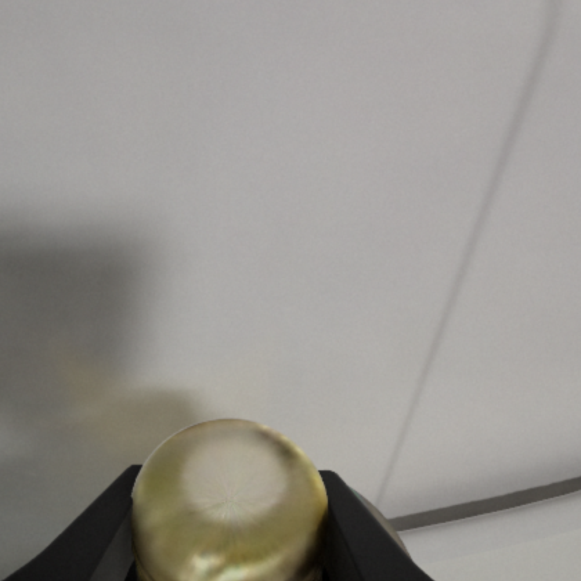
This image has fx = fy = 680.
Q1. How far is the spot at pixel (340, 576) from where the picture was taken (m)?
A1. The depth is 0.087 m.

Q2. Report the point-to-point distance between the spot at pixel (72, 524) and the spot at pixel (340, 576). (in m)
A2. Roughly 0.034 m in a straight line.

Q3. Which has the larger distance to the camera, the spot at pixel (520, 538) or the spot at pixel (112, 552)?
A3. The farther one is the spot at pixel (520, 538).

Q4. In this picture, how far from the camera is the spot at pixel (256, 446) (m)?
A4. Roughly 0.101 m from the viewpoint.

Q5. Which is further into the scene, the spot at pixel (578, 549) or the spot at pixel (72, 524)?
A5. That would be the spot at pixel (578, 549).

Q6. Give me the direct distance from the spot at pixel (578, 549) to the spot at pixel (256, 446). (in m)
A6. Around 0.199 m, point to point.

